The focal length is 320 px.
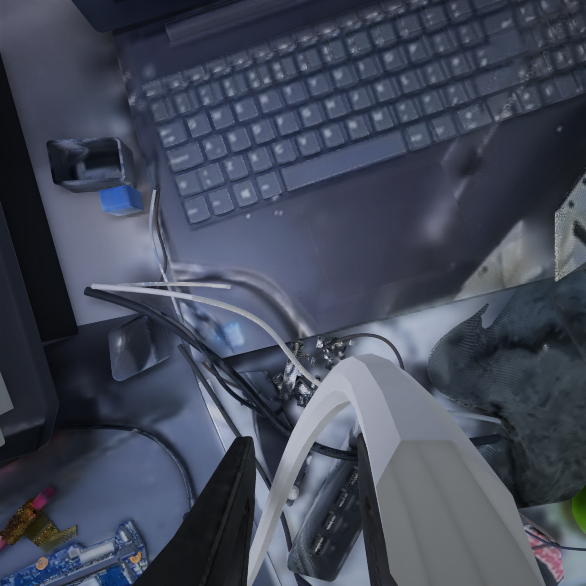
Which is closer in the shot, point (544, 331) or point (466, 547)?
point (466, 547)

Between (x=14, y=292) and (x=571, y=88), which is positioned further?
(x=571, y=88)

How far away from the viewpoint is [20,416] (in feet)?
0.67

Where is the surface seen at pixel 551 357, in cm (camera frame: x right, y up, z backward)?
(19.1, -4.8, -24.0)

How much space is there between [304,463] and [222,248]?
0.592 ft

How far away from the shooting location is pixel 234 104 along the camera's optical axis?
0.24m

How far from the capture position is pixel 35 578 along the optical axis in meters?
0.26

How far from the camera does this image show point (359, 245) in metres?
0.24

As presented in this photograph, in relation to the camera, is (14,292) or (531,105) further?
(531,105)

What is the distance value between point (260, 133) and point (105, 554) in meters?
0.35

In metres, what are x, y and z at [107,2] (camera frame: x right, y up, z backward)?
(-0.122, 0.191, -0.214)

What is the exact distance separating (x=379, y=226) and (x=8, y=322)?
25.3cm

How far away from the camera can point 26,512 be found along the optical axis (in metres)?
0.25

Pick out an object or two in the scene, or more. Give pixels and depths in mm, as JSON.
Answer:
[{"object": "small black open container", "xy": [71, 155], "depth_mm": 246}, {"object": "pink rod", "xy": [35, 531], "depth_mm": 261}, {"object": "rounded square plate", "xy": [135, 348], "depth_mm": 228}]

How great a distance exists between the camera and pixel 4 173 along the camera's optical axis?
0.22 m

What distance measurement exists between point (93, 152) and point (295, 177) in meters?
0.15

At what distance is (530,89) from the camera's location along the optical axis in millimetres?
232

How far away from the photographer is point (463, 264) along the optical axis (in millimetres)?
241
